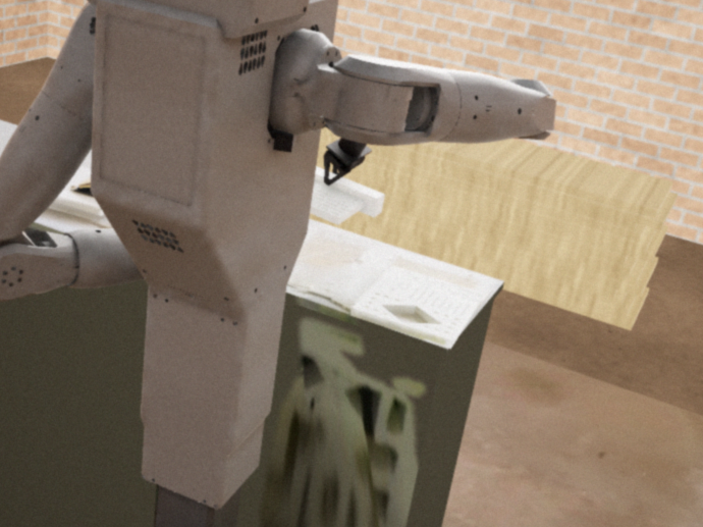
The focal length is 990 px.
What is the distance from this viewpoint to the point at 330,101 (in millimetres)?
1396

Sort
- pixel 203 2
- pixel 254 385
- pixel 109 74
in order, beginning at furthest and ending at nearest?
pixel 254 385
pixel 109 74
pixel 203 2

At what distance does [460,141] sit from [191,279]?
47.3 cm

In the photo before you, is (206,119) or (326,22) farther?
(326,22)

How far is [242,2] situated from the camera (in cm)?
119.7

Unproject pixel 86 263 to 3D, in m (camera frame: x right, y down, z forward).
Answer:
(-0.454, 0.000, 1.684)

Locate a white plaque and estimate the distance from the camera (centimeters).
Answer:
(441,297), 211.8 centimeters

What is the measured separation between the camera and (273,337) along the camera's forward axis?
1702 mm

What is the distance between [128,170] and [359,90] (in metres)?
0.336

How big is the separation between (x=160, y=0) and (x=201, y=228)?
0.302 metres

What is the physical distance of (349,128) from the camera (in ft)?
4.563

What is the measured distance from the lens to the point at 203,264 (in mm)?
1434

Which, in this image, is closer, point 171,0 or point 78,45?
point 171,0

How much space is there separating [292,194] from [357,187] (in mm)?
620

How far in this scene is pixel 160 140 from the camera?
1305 mm

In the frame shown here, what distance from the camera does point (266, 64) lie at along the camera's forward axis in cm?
136.4

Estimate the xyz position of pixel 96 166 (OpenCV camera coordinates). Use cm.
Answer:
(-35.2, -13.4, 135.8)

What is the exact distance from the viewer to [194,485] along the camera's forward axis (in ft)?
5.678
